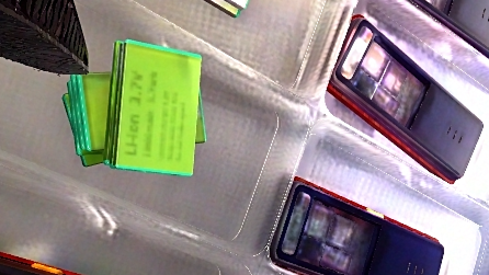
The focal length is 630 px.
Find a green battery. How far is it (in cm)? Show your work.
Position in the image: (149, 99)
Edge pixels: (152, 171), (162, 47)
Span in pixels = √((162 - 152)² + (171 - 47)²) = 124 px
True span ≈ 5.6 cm
Distance = focal length × true span / span in pixels = 630 × 5.6 / 124 = 28.5 cm
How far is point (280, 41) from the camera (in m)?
0.354
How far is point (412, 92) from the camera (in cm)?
39.6
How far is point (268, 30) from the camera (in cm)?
35.0
